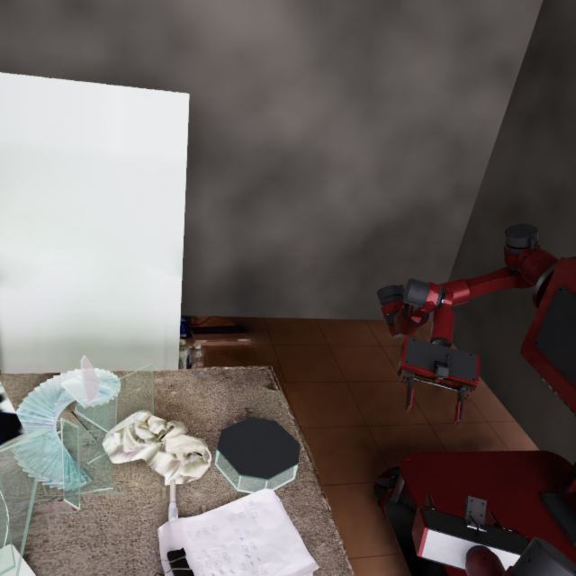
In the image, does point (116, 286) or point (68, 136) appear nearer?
point (68, 136)

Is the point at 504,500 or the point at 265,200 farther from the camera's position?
the point at 265,200

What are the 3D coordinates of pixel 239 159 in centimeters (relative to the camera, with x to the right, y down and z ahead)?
(-21.6, -57.5, 245.5)

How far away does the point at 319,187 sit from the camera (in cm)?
260.4

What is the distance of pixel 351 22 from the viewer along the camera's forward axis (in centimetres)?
227.4

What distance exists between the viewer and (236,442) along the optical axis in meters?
0.992

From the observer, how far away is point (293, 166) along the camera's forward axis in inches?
99.47

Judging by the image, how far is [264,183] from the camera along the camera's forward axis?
253.3 centimetres

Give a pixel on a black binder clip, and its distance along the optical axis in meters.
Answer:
[176,560], 0.794 meters

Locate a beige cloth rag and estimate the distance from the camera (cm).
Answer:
(182,461), 94.8 cm

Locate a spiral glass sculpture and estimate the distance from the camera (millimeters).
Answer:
(88, 466), 868 millimeters

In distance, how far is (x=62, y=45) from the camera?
2088mm

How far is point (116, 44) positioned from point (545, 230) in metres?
1.911

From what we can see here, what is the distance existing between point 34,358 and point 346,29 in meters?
1.773

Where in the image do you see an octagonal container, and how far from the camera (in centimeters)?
(246, 440), 100.0 centimeters

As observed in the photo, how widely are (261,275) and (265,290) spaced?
3.46 inches

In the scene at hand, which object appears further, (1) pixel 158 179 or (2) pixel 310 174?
(2) pixel 310 174

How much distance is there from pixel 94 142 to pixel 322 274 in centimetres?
144.3

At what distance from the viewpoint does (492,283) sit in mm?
1567

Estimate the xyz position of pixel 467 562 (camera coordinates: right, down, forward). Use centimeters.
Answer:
(23.2, 35.6, 70.8)

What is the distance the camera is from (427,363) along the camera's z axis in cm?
114.5
